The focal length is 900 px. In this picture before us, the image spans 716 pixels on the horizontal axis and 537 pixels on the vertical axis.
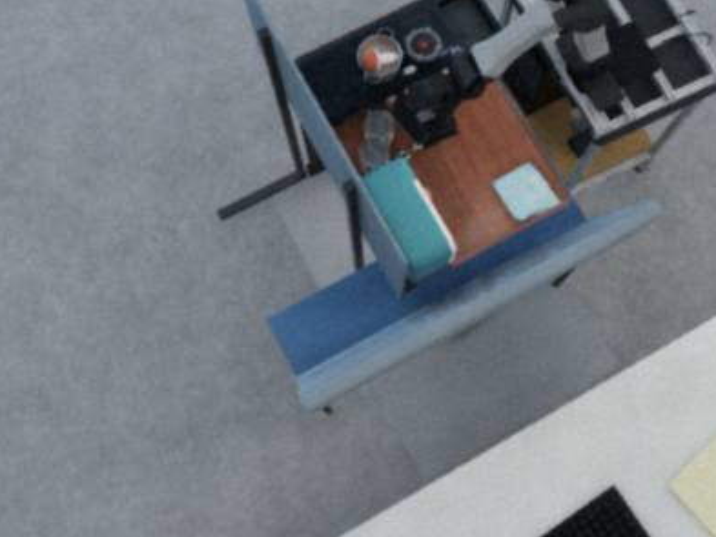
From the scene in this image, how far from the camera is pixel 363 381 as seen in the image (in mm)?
1656

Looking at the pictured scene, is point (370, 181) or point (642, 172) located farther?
point (642, 172)

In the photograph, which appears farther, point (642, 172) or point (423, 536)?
point (642, 172)

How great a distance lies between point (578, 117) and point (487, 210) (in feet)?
0.99

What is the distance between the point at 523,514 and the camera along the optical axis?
1766mm

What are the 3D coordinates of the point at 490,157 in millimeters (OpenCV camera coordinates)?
(294, -246, 1962)

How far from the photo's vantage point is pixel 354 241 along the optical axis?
2104 mm

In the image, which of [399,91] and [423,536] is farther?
[399,91]

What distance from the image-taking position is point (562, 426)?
1.80 meters

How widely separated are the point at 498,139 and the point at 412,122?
28.0 cm

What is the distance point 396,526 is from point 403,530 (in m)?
0.02

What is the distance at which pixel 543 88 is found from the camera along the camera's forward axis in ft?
7.74

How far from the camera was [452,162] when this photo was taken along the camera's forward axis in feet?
6.44

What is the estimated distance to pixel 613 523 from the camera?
1742mm

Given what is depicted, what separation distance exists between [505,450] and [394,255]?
1.479 feet

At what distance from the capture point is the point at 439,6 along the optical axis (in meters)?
2.02

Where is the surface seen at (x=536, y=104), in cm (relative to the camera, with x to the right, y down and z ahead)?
(49.9, -45.9, 246.5)

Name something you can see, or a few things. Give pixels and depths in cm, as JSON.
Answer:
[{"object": "light teal folded towel", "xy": [529, 184], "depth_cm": 193.5}, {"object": "black keyboard", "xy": [607, 517], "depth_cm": 174.6}]
